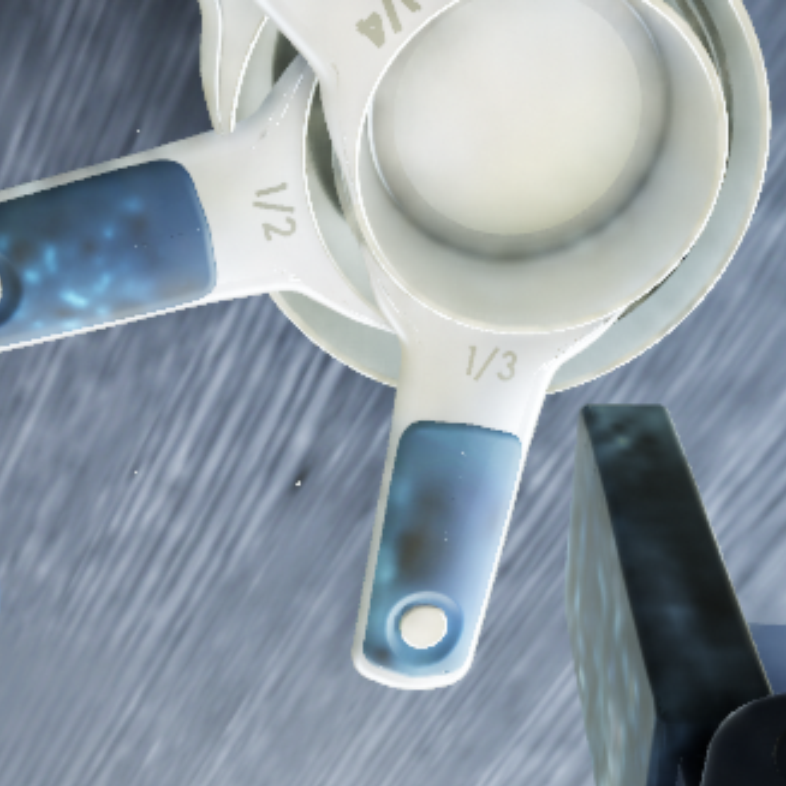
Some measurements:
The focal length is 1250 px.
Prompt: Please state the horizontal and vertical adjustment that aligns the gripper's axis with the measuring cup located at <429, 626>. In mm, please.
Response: 17 to the right and 87 down

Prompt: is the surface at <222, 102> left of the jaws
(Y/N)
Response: Y

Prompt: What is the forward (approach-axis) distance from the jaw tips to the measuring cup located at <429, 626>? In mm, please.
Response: 88

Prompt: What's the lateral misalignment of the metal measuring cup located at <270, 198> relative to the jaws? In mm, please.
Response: 10 to the left

